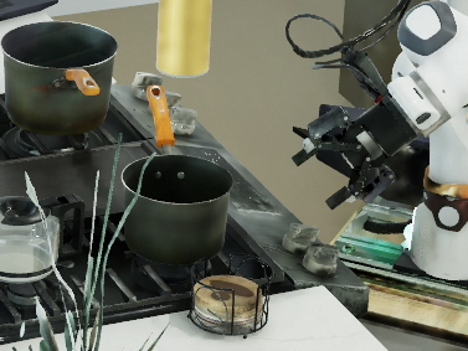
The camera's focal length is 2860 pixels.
The true width of the large dark pot @ column 61, row 99 is 0.17 meters.
The large dark pot @ column 61, row 99 has a depth from the camera of 4.60 meters.
Between the dark pot @ column 174, row 221 and the potted green plant @ column 70, row 324, the distance is 0.89 meters.
The large dark pot @ column 61, row 99 and the cast iron grate @ column 121, row 287 are 0.51 meters apart.
